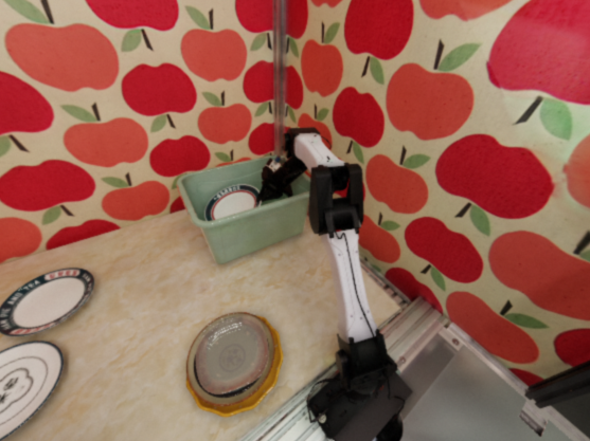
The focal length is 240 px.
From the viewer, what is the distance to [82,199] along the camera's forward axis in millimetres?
746

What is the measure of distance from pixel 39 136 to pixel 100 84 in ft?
0.628

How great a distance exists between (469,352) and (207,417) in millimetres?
590

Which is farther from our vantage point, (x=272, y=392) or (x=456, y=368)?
(x=456, y=368)

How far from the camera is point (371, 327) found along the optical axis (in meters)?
0.427

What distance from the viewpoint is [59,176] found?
0.688 metres

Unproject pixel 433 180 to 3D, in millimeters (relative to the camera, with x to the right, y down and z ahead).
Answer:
(309, -89, 516)

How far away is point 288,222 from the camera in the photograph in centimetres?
76.0

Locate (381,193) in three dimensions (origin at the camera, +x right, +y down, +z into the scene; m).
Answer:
(0.242, -0.076, 0.651)

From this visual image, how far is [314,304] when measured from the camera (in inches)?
25.56

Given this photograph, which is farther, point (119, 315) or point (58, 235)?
point (58, 235)

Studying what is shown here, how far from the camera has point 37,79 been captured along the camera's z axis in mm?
570

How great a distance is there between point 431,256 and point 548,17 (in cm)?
46.8

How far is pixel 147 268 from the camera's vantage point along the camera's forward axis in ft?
2.361

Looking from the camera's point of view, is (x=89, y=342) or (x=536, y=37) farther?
(x=89, y=342)

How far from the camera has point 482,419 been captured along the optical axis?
47.0 cm

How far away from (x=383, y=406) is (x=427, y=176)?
48.5cm
